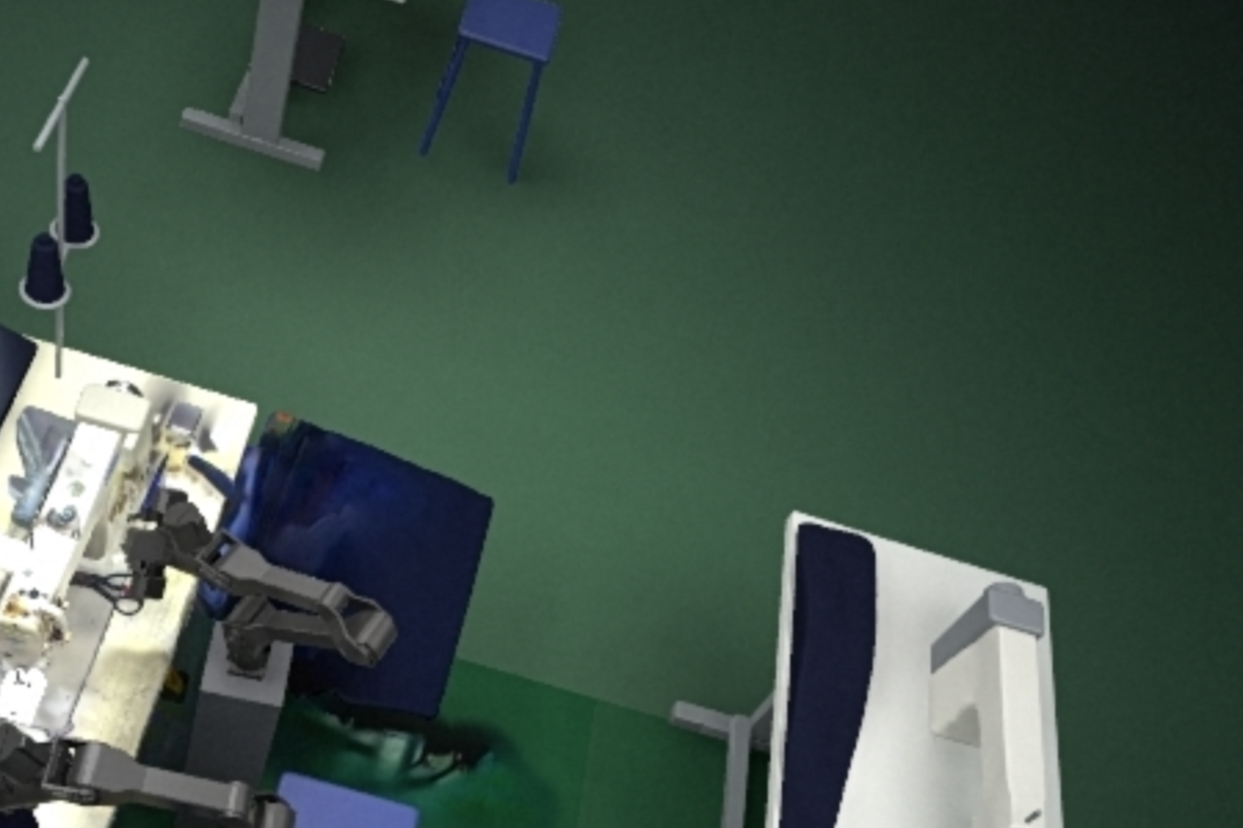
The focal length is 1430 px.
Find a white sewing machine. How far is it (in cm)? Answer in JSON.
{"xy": [23, 644], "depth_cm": 218.7}
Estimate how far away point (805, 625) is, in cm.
267.4
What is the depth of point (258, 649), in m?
2.363
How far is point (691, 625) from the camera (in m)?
3.596
